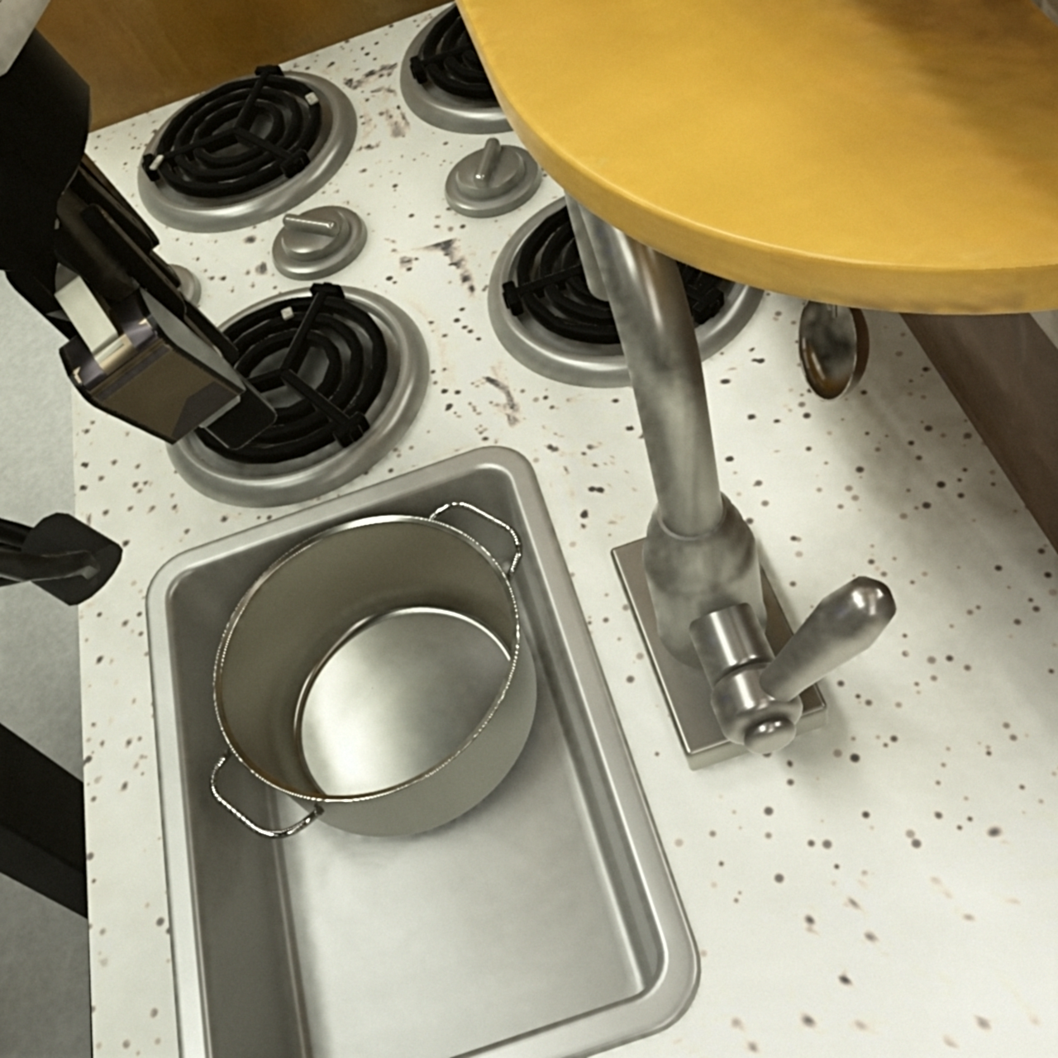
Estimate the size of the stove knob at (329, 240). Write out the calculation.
True span ≈ 5.3 cm
Edges: (271, 253), (367, 232)
Span in the image = √((367 − 271)² + (253 − 232)²) = 98 px
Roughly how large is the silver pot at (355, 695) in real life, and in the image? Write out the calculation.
True span ≈ 13.2 cm
Edges: (214, 672), (534, 667)
Span in the image = √((534 − 214)² + (672 − 667)²) = 320 px
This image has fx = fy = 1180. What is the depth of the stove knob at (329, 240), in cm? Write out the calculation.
Depth = focal length × true span / span in the image = 1180 × 5.3 / 98 = 63.8 cm
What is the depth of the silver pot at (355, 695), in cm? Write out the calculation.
Depth = focal length × true span / span in the image = 1180 × 13.2 / 320 = 48.7 cm
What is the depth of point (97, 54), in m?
0.696
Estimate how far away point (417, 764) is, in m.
0.507
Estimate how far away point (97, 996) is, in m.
0.421
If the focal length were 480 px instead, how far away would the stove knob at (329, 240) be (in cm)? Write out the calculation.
Depth = focal length × true span / span in the image = 480 × 5.3 / 98 = 26.0 cm
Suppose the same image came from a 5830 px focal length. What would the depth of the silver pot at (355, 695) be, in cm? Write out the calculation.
Depth = focal length × true span / span in the image = 5830 × 13.2 / 320 = 240.5 cm
